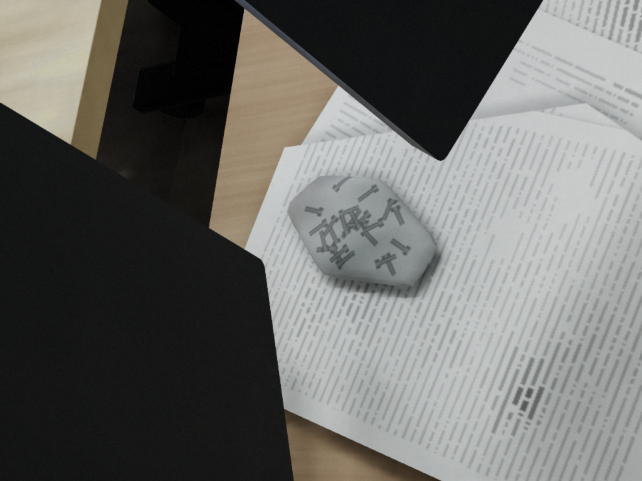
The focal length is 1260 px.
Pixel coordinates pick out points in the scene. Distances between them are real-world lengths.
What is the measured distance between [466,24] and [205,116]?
57.71 inches

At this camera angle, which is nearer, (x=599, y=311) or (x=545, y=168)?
(x=599, y=311)

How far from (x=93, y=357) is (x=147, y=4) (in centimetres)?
169.1

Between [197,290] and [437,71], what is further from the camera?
[197,290]

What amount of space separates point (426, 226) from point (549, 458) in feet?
0.516

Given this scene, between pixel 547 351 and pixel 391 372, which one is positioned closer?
pixel 547 351

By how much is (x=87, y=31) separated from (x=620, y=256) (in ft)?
1.353

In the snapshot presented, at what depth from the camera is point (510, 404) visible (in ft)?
2.166

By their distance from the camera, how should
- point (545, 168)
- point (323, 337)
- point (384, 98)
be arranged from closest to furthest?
point (384, 98)
point (545, 168)
point (323, 337)

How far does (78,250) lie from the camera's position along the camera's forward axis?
0.569m

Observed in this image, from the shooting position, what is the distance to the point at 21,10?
3.023ft

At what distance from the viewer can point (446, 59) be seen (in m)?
0.548

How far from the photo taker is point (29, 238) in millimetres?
543

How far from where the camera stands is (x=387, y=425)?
0.698 meters

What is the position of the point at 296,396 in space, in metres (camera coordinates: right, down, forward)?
(-0.015, 0.092, 0.740)

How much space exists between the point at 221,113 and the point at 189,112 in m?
0.050

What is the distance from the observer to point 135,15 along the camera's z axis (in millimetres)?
2181

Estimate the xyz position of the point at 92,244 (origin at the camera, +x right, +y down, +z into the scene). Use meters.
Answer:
(-0.105, 0.002, 0.579)

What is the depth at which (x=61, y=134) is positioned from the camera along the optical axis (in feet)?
2.764

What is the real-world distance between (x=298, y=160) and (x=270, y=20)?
322 mm

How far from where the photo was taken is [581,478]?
62.6cm

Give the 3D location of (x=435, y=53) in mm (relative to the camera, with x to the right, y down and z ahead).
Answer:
(49, -81, 542)

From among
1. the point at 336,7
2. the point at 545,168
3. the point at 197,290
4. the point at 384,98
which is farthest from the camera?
the point at 545,168
